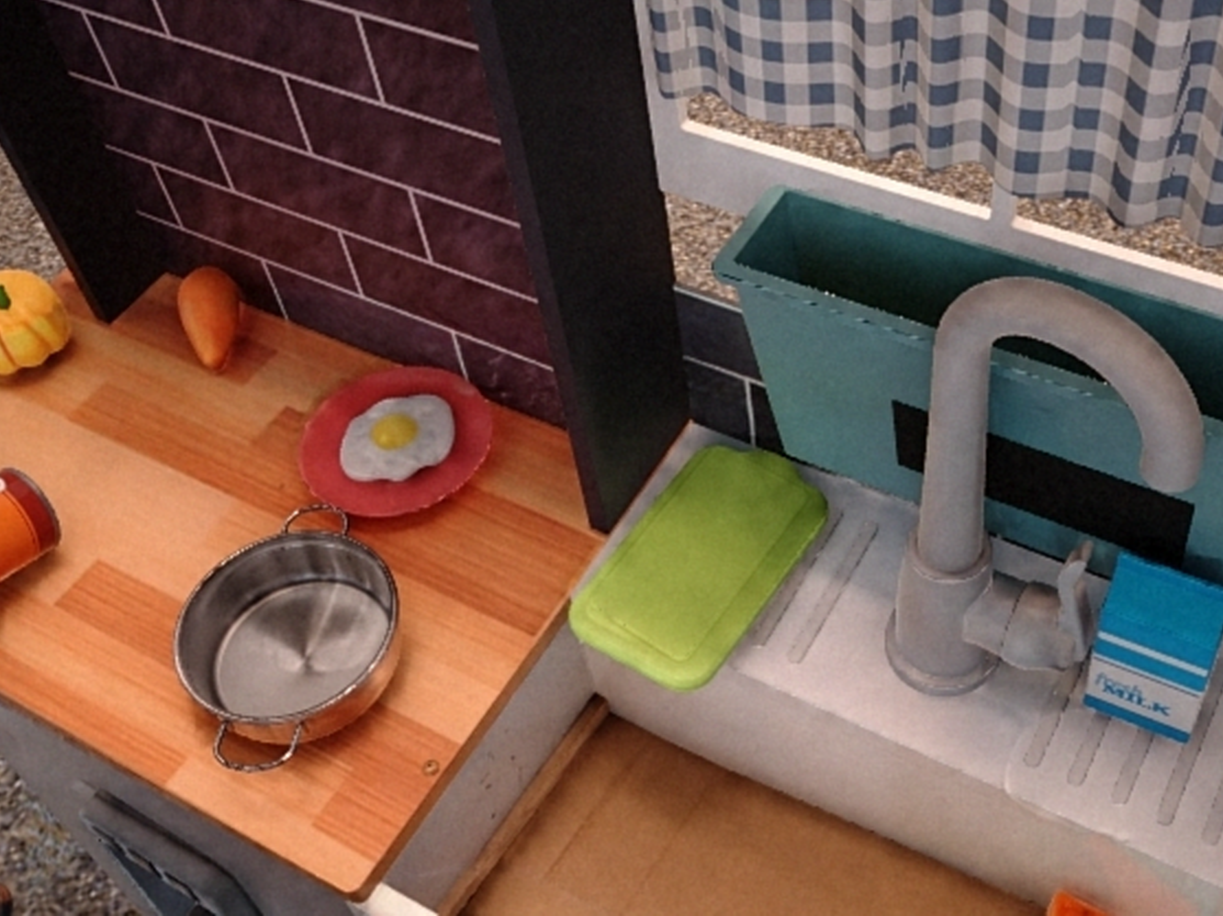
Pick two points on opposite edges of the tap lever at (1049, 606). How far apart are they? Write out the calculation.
Physical size: about 2.9 cm
Edge pixels: (1016, 606), (1089, 606)
Size in the image = 1089 - 1016 = 73 px
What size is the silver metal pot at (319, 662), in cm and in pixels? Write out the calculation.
Physical size: about 9.6 cm
Edge pixels: (195, 701), (390, 571)
Size in the image = sqrt((390 - 195)^2 + (701 - 571)^2) = 234 px
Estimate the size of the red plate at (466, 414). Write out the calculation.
Physical size: about 9.7 cm
Edge pixels: (299, 441), (491, 441)
Size in the image = 491 - 299 = 192 px
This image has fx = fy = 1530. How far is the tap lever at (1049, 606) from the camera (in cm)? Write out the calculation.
Depth = focal length * physical size / size in the image = 1530 * 2.9 / 73 = 60.8 cm
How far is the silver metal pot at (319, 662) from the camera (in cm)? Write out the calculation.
Depth = focal length * physical size / size in the image = 1530 * 9.6 / 234 = 62.8 cm
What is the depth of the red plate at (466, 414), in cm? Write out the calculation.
Depth = focal length * physical size / size in the image = 1530 * 9.7 / 192 = 77.3 cm
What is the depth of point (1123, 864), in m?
0.610
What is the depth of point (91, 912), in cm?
118.2
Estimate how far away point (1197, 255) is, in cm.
153.7
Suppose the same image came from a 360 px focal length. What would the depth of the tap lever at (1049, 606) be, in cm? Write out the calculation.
Depth = focal length * physical size / size in the image = 360 * 2.9 / 73 = 14.3 cm
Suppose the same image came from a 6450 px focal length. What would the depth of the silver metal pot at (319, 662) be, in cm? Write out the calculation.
Depth = focal length * physical size / size in the image = 6450 * 9.6 / 234 = 264.6 cm
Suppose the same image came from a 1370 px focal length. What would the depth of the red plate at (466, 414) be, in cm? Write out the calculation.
Depth = focal length * physical size / size in the image = 1370 * 9.7 / 192 = 69.2 cm
